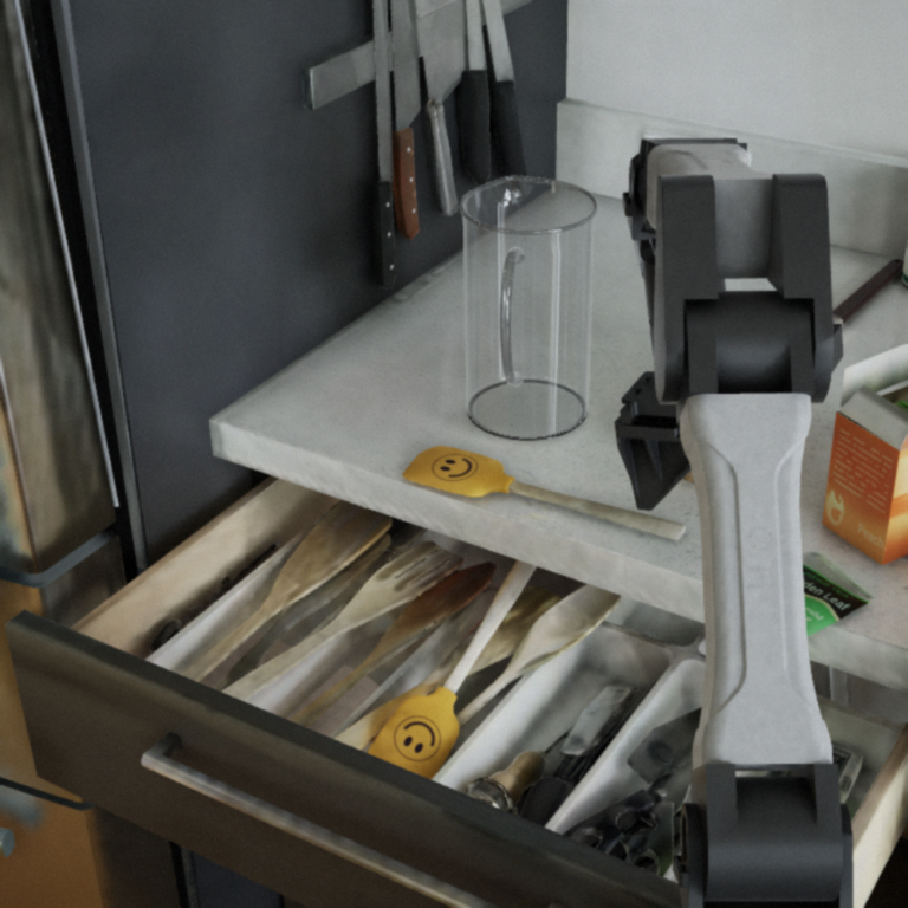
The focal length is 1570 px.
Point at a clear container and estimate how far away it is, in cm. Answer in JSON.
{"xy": [512, 358], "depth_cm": 126.7}
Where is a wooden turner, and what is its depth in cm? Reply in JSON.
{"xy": [312, 563], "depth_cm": 140.1}
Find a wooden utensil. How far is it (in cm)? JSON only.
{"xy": [383, 595], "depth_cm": 135.3}
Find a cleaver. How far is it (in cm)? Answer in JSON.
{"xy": [440, 67], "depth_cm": 154.3}
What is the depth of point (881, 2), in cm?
156.6
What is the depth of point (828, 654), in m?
1.15
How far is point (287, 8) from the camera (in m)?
1.34
